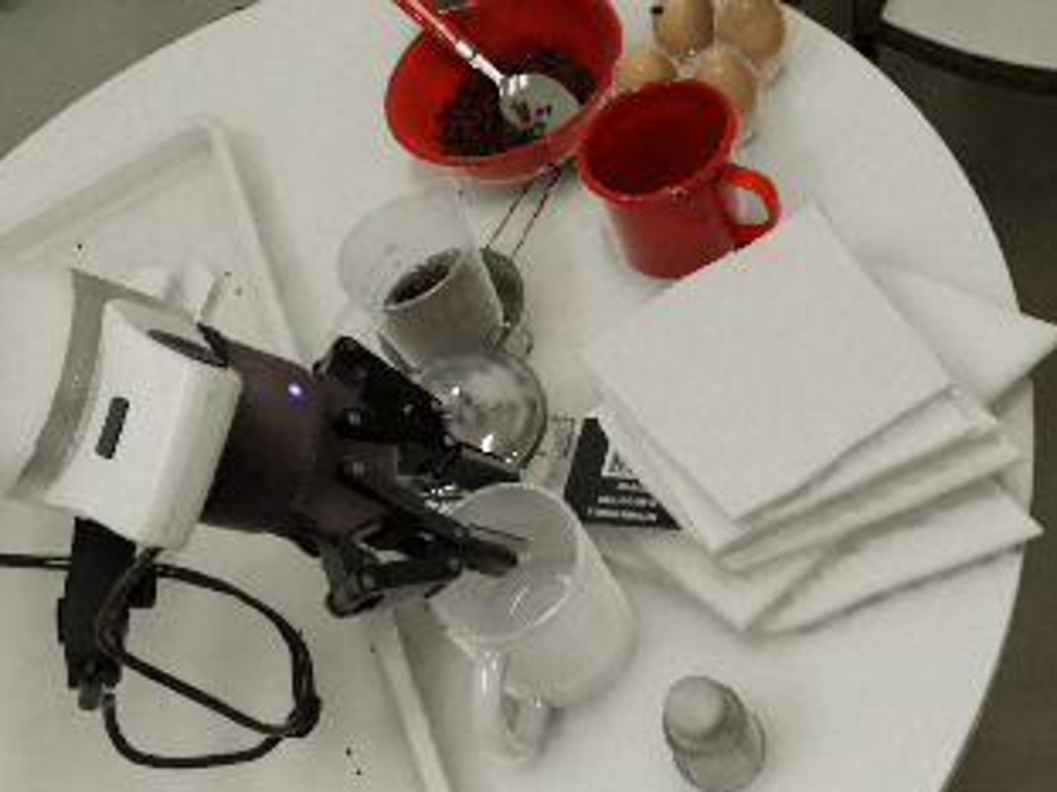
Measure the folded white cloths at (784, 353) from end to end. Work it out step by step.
Actual size ≈ 13.4 cm
Opposite edges: (652, 441), (883, 289)
Apparent size = √((883 - 652)² + (441 - 289)²) = 277 px
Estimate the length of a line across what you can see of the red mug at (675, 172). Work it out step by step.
Actual size ≈ 7.9 cm
Opposite edges: (604, 210), (733, 143)
Apparent size = √((733 - 604)² + (210 - 143)²) = 145 px
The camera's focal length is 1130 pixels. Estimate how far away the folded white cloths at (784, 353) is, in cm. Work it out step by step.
Depth = focal length · actual size / apparent size = 1130 · 13.4 / 277 = 54.7 cm
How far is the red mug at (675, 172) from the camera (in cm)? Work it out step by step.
Depth = focal length · actual size / apparent size = 1130 · 7.9 / 145 = 61.6 cm
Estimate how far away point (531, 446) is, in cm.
62.0
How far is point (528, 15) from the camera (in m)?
0.78
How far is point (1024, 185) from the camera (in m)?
1.49
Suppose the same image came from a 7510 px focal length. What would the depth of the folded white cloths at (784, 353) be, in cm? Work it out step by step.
Depth = focal length · actual size / apparent size = 7510 · 13.4 / 277 = 363.3 cm
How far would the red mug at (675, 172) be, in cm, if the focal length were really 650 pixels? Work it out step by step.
Depth = focal length · actual size / apparent size = 650 · 7.9 / 145 = 35.4 cm
